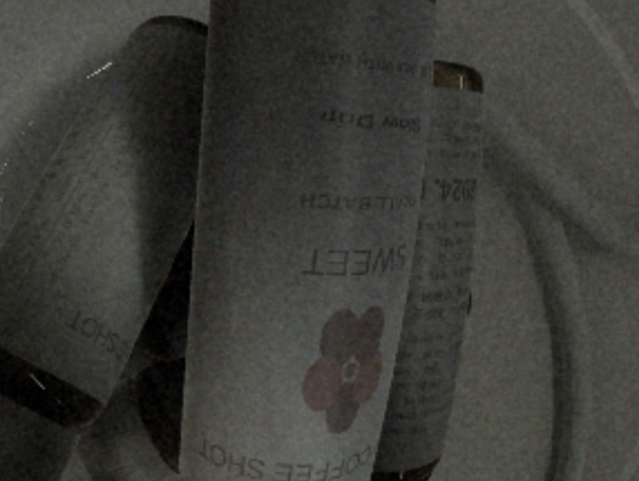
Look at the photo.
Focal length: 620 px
Input: What distance separates the small bottle at (275, 432) from the camera? Answer in a sentence.
Output: The small bottle at (275, 432) is at a depth of 0.060 m.
Input: What distance is the spot at (153, 441) from the camera at? Answer in a sentence.
Output: Looking through the camera, the spot at (153, 441) is about 0.103 m away.
Input: Compute the norm of the vector from the small bottle at (275, 432) to the spot at (144, 43). Answer in a sentence.
Output: The real-world distance between the small bottle at (275, 432) and the spot at (144, 43) is approximately 0.063 m.
Input: Find the depth of the spot at (472, 146). Answer in a sentence.
Output: The spot at (472, 146) appears at a camera distance of 0.084 m.
Input: The spot at (99, 168) — depth? Tell me briefly.
Output: The spot at (99, 168) is at a depth of 0.079 m.
Input: Quick one: depth of the spot at (132, 446)? Answer in a sentence.
Output: The distance between the camera and the spot at (132, 446) comes out to 0.101 m.
Input: How far does the spot at (99, 168) sit from the spot at (472, 146)? Answer in a sentence.
Output: A straight line from the spot at (472, 146) to the spot at (99, 168) would be 0.051 m long.
